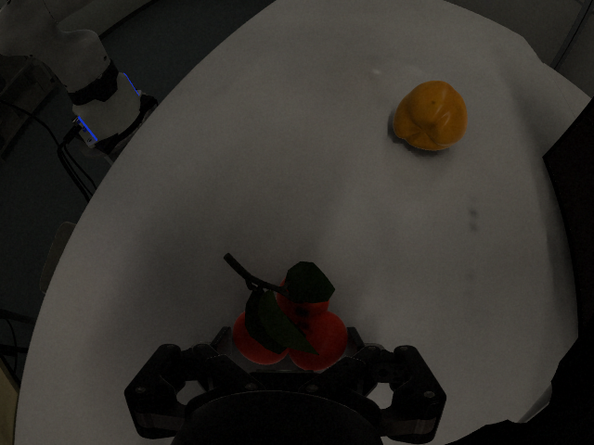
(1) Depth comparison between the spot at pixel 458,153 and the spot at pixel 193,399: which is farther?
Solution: My answer is the spot at pixel 458,153.
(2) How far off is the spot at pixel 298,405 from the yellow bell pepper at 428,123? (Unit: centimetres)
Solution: It's about 26.4 cm.
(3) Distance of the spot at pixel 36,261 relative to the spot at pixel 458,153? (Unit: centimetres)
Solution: They're about 188.1 cm apart.
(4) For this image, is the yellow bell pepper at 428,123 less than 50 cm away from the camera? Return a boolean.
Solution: True
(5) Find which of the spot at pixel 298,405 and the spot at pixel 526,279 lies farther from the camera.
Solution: I think the spot at pixel 526,279.
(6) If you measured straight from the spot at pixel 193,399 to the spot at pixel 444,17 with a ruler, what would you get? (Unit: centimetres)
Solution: Estimated: 89.6 cm.
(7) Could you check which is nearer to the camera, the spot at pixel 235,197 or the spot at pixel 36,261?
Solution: The nearer one is the spot at pixel 235,197.
